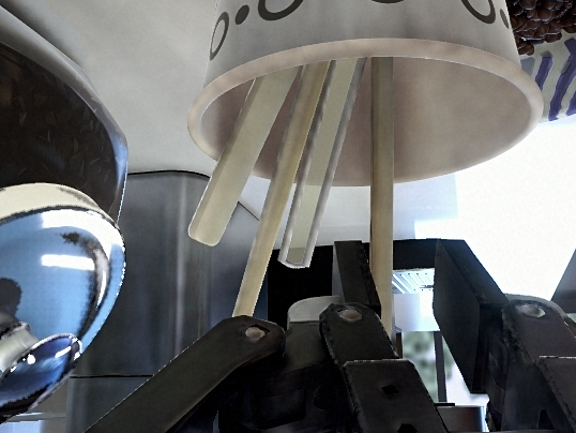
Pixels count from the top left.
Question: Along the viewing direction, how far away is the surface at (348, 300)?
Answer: ~13.6 cm

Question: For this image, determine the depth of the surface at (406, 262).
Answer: ~81.3 cm

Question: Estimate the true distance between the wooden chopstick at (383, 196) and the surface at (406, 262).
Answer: ~62.1 cm

